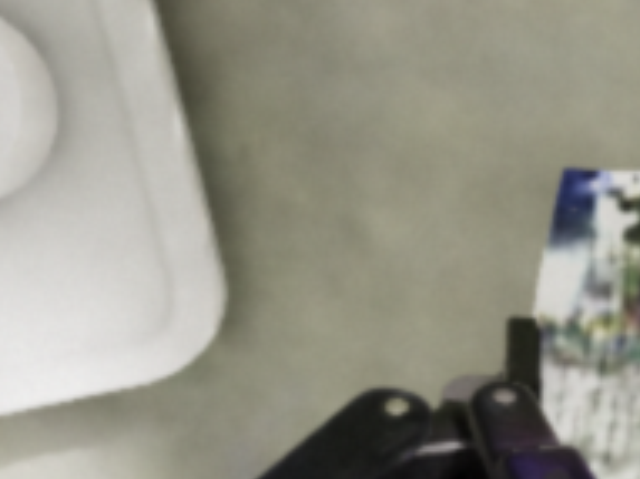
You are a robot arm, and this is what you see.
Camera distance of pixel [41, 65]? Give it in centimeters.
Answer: about 20.7 centimeters
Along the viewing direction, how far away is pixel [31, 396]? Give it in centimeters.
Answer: about 21.3 centimeters
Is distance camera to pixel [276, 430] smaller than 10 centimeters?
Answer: no
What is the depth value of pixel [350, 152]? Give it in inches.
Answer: about 8.7 inches
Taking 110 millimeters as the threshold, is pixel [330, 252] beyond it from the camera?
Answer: yes
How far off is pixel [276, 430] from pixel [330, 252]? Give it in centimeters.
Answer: about 6.1 centimeters
